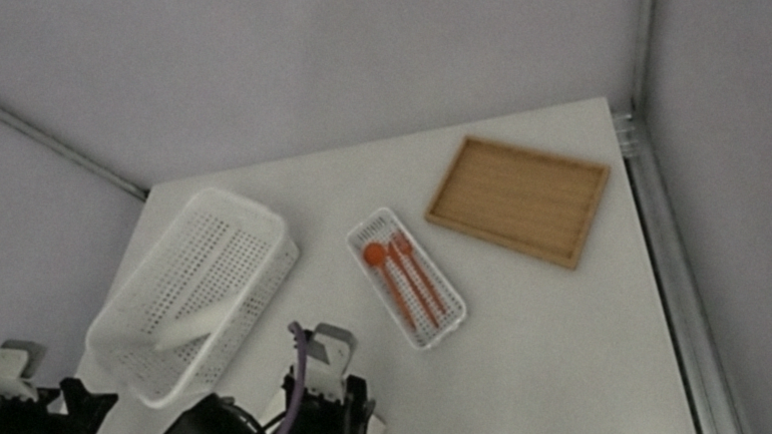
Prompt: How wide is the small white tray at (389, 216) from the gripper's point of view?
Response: My estimate is 0.105 m.

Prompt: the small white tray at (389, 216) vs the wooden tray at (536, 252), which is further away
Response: The farther one is the small white tray.

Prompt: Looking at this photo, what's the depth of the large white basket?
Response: The large white basket sits about 0.787 m away.

